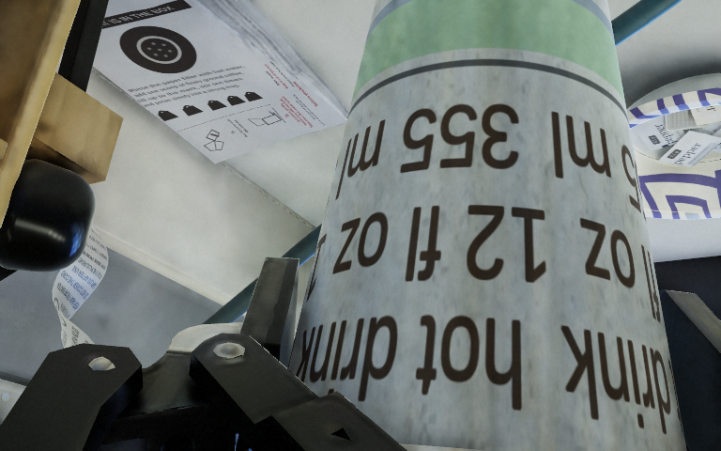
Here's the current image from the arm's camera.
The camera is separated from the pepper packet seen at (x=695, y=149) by 47.9 centimetres.
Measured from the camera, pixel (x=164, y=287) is 52.5 centimetres away.
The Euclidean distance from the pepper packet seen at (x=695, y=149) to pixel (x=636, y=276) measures 38.8 centimetres.
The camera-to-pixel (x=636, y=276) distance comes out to 13.5 centimetres.
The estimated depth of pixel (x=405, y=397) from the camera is 11.8 centimetres.
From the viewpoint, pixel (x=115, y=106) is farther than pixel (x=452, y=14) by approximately 32.9 centimetres.
